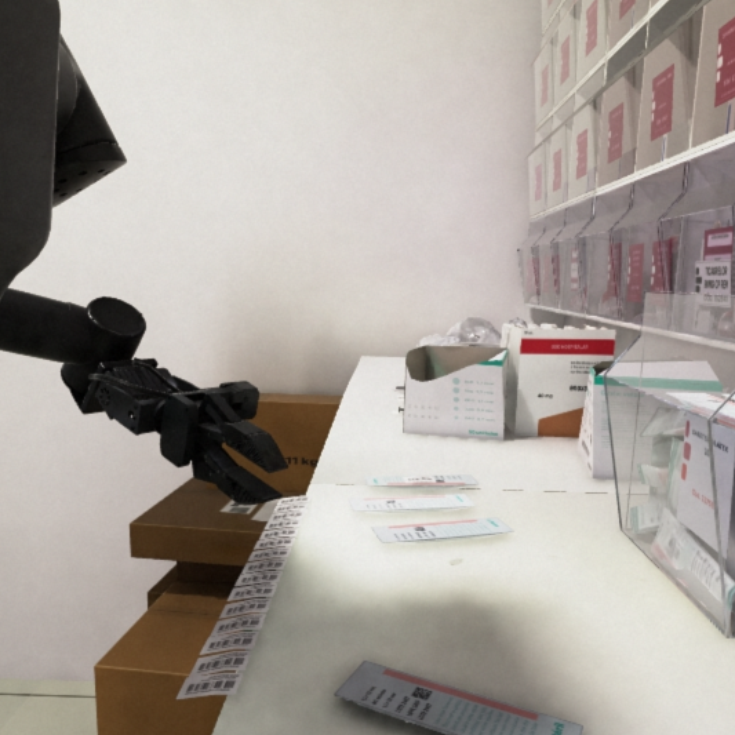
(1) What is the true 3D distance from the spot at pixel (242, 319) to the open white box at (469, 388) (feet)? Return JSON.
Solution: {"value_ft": 3.8}
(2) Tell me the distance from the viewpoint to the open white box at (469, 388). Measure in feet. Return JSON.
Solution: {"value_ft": 3.1}
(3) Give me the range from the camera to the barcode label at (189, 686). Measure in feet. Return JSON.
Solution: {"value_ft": 1.2}
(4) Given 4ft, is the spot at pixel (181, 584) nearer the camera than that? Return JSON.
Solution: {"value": false}
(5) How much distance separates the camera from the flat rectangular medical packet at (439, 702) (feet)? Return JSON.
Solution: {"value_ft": 1.1}
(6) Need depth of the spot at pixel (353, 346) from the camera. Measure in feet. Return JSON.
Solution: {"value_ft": 6.5}
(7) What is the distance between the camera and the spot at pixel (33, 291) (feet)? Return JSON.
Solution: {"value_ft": 6.5}
